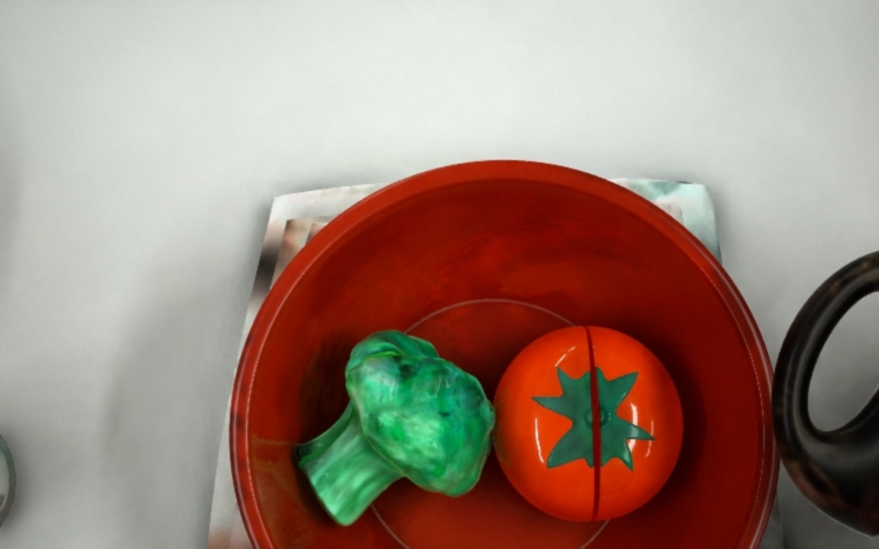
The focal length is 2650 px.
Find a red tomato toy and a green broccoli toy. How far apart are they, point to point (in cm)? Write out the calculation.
Red tomato toy: at (552, 390), depth ≈ 78.9 cm
Green broccoli toy: at (372, 343), depth ≈ 79.1 cm
Difference across the image ≈ 5.5 cm
Depth difference = 79.1 - 78.9 = 0.2 cm
Straight-line distance = sqrt(difference across the image^2 + depth difference^2) = sqrt(5.5^2 + 0.2^2) = 5.5 cm
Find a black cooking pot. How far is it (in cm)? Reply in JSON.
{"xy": [822, 462], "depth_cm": 74.0}
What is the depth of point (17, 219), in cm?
84.6
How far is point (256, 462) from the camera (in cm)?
77.9
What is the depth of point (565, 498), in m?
0.789
